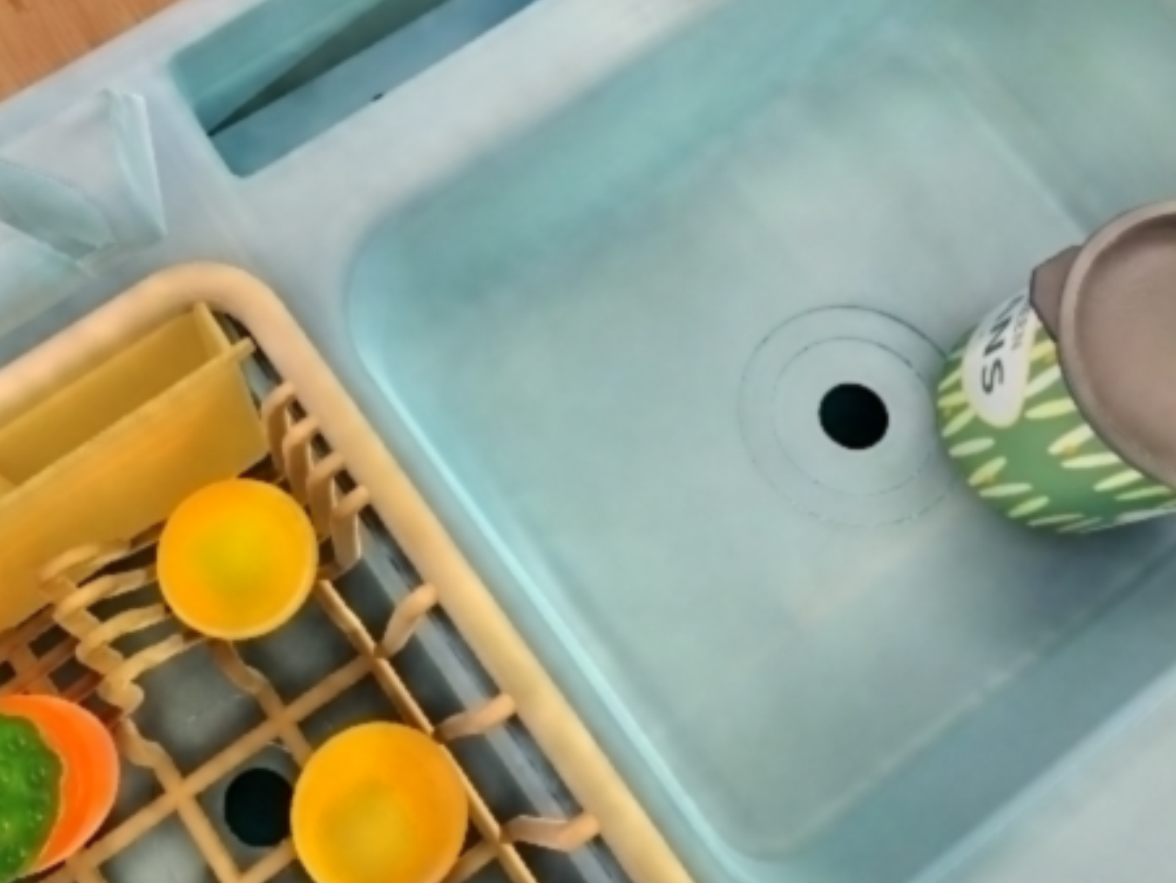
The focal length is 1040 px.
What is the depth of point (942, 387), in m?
0.27
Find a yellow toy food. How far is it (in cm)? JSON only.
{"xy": [408, 837], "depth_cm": 19.8}
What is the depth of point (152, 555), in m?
0.25
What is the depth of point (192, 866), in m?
0.24
